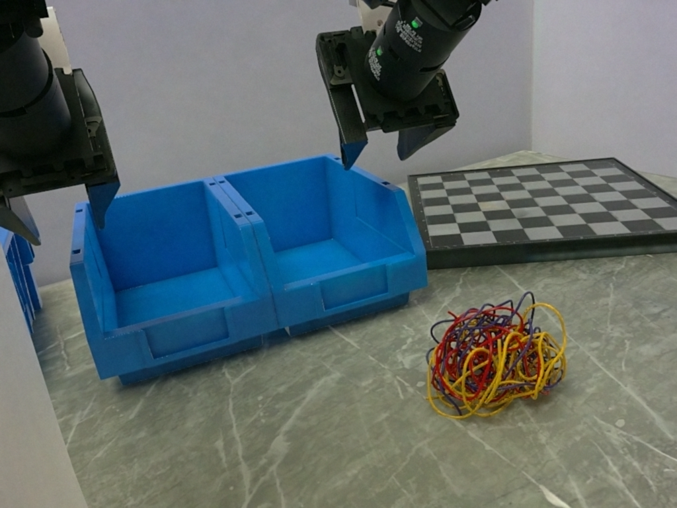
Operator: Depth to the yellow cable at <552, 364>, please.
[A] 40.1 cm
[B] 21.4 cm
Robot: A
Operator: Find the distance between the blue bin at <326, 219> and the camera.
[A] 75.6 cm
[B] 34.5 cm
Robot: A
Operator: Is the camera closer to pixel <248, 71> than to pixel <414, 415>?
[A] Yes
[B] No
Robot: B
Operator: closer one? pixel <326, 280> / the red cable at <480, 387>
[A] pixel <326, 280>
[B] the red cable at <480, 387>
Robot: B
